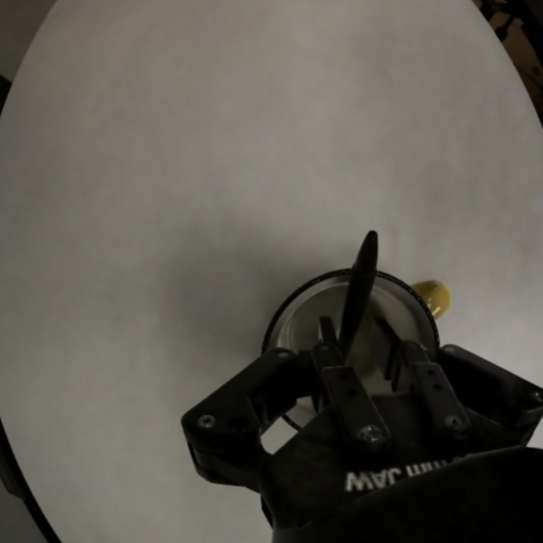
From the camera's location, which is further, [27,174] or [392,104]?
[27,174]

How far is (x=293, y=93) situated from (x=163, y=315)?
0.763 ft

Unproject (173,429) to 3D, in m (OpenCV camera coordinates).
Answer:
(-0.093, 0.145, 0.224)

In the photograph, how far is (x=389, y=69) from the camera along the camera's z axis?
0.225 metres

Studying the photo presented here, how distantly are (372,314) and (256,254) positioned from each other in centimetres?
10.3

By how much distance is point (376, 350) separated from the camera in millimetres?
147

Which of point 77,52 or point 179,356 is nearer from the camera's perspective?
point 179,356

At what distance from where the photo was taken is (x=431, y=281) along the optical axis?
0.547 feet

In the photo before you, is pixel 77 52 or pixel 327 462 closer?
pixel 327 462

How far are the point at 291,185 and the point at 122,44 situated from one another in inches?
12.41

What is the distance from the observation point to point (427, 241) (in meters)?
0.215

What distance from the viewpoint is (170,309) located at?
9.00 inches

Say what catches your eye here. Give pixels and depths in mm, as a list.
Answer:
- black pen (367, 253): 113 mm

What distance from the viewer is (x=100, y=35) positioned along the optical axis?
0.847ft

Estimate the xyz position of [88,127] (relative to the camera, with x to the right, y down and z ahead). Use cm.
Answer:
(-21.0, -16.5, 24.7)

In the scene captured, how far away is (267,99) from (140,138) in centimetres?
12.8

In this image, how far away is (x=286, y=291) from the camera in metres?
0.222

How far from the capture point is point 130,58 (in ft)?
0.816
